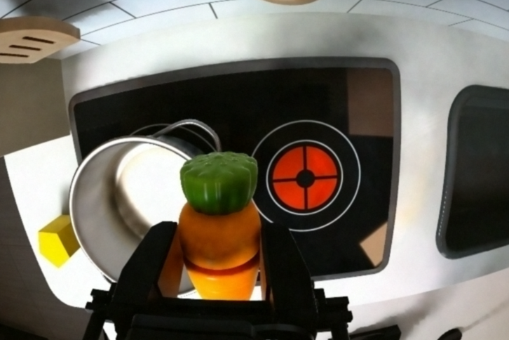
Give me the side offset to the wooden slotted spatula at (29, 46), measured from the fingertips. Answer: Left 8.6 cm.
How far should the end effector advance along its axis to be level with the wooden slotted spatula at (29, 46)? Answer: 1.5 cm.
